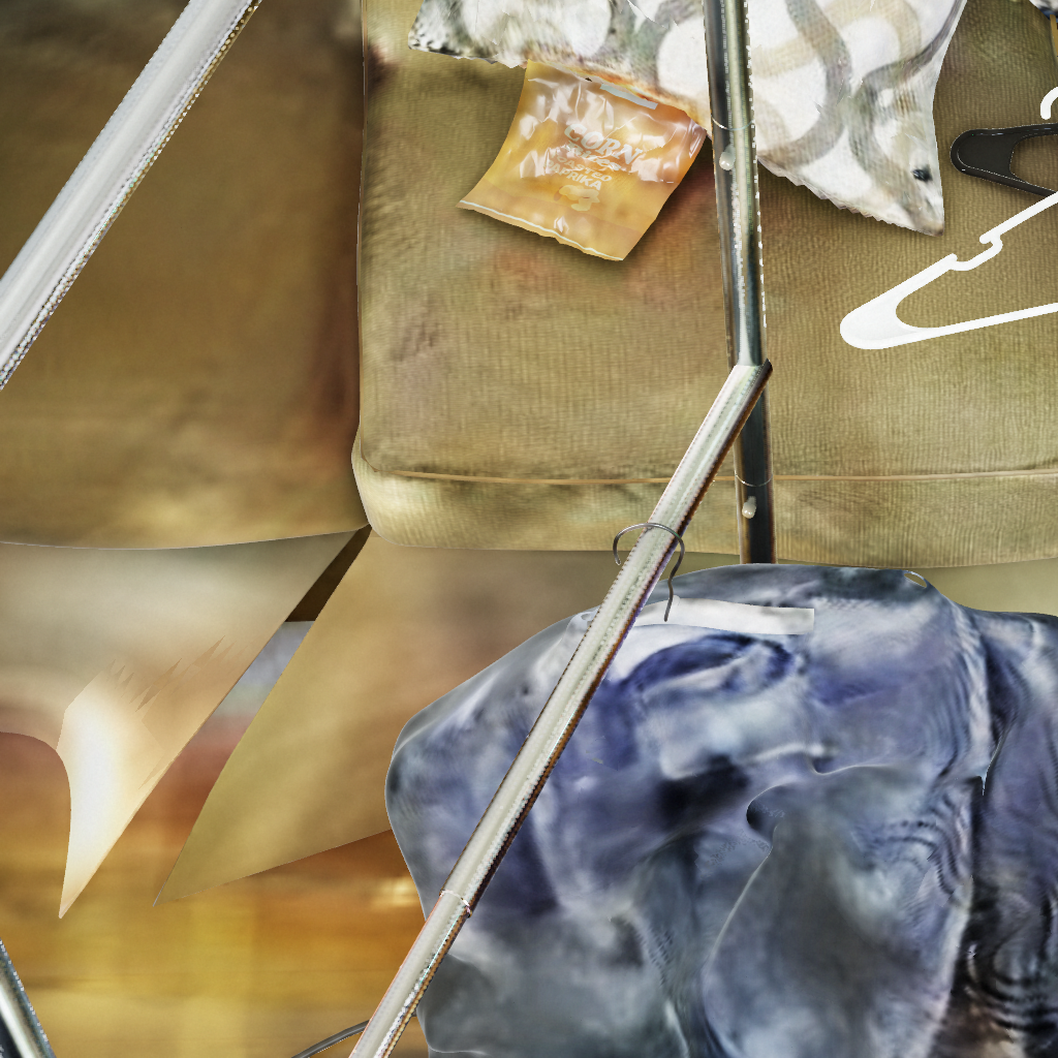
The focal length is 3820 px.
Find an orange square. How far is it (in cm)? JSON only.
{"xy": [574, 129], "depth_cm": 281.4}
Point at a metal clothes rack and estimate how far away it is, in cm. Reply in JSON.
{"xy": [739, 230], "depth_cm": 214.2}
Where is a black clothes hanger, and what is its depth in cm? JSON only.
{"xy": [992, 150], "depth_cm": 283.5}
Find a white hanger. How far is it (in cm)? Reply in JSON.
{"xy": [884, 325], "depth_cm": 249.7}
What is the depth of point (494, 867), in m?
2.102
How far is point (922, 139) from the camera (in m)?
2.799
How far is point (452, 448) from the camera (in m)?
2.749
